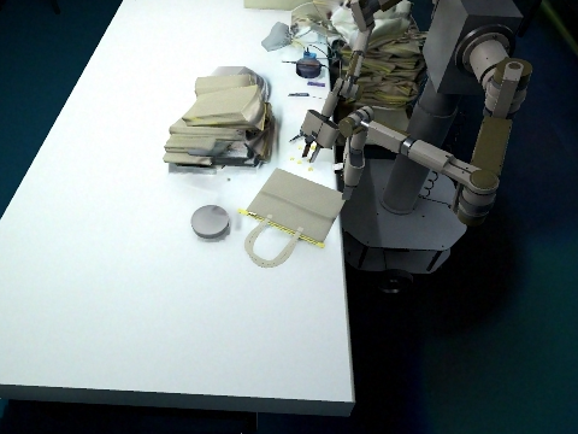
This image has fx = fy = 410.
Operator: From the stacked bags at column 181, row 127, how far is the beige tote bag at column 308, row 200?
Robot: 0.56 m
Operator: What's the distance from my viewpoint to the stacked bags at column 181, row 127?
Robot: 1.57 m
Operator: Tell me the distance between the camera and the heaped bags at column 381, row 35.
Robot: 2.04 m
